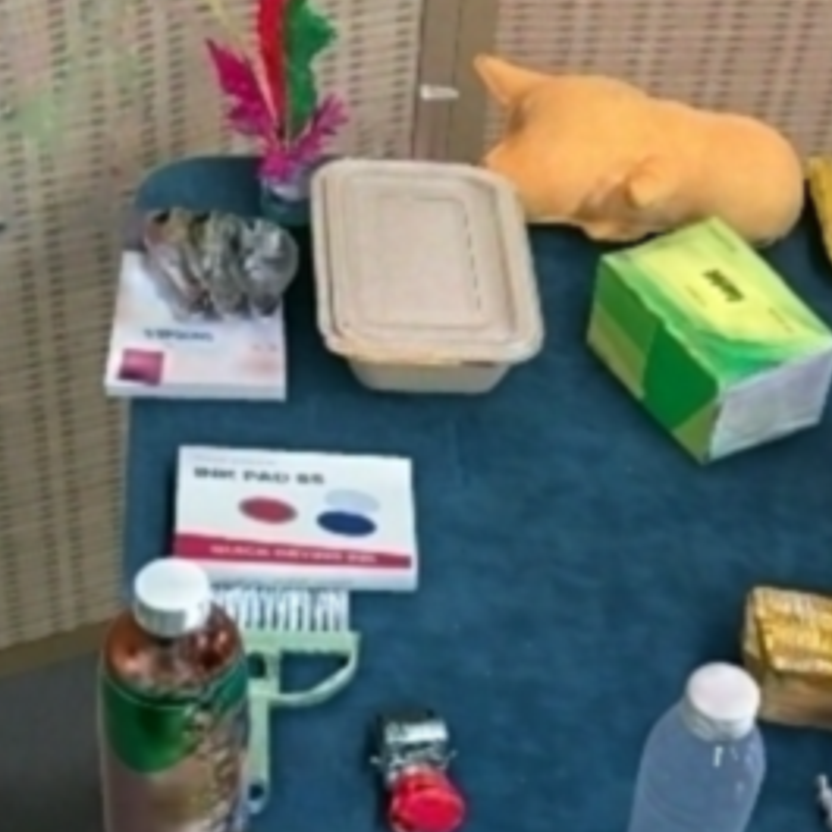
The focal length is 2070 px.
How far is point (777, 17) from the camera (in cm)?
173.1
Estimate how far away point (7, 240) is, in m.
1.586
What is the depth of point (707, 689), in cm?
92.3
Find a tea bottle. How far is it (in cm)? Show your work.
Position in the image: (183, 729)
Edge pixels: (101, 751), (251, 751)
Apparent span = 251 - 101 = 150 px
Actual span ~ 6.5 cm
Distance from the camera = focal length * actual span / apparent span = 2070 * 6.5 / 150 = 89.7 cm
